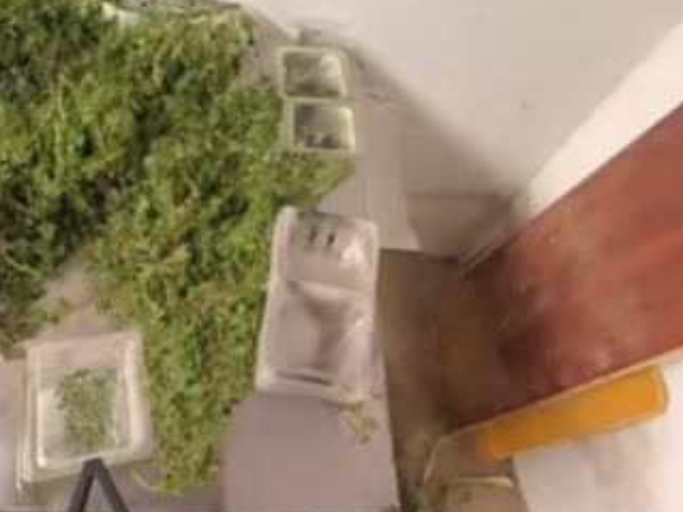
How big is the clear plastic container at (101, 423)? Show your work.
True size ≈ 11.3 cm
Edge pixels: (27, 411), (147, 397)
Apparent size = sqrt((147 - 27)^2 + (411 - 397)^2) = 121 px
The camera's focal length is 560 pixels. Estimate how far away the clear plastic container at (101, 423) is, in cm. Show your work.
Depth = focal length * true size / apparent size = 560 * 11.3 / 121 = 52.3 cm
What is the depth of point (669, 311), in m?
0.979
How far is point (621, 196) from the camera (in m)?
1.103
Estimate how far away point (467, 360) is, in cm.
151.9
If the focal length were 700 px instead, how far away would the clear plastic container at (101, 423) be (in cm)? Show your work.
Depth = focal length * true size / apparent size = 700 * 11.3 / 121 = 65.4 cm
